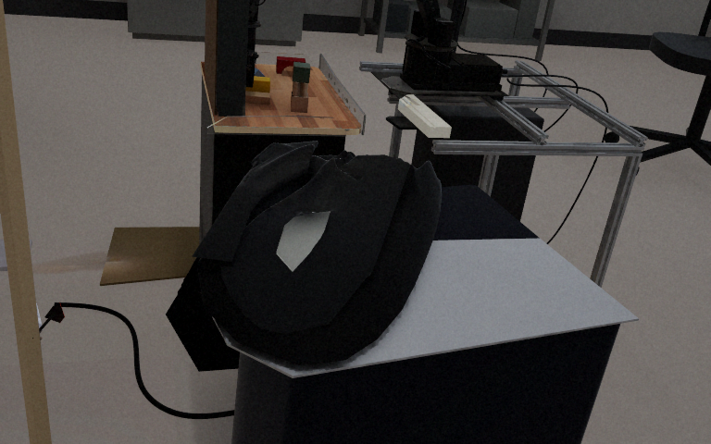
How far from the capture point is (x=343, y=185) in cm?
102.5

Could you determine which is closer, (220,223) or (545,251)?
(220,223)

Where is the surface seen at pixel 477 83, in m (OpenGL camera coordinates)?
(0.245, 0.279, -1.463)

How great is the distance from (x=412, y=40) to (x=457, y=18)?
1.198 feet

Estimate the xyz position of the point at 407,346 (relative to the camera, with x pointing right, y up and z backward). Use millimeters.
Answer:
(57, -136, -793)

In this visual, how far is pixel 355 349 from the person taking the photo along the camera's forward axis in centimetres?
76.2

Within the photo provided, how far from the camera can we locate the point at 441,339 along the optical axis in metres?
0.813

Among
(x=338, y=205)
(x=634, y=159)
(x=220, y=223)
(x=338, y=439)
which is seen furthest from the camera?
(x=634, y=159)

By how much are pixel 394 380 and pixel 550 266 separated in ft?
1.042

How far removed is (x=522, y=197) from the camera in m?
1.760

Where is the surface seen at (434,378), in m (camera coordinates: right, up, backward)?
(0.090, -0.178, -0.822)

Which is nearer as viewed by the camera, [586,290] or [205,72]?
[586,290]

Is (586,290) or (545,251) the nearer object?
(586,290)

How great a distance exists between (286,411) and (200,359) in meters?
0.418

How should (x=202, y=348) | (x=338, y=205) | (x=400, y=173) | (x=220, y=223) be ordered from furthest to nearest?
(x=202, y=348), (x=400, y=173), (x=338, y=205), (x=220, y=223)

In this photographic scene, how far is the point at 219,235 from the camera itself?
0.890 metres

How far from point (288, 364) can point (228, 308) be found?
10.2 centimetres

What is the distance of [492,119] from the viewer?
164.1 centimetres

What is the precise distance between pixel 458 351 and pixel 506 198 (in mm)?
987

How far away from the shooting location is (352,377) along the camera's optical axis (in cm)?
77.2

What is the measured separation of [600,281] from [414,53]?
61.2 cm

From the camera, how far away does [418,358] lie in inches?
31.39

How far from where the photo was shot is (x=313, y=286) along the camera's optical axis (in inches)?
32.40
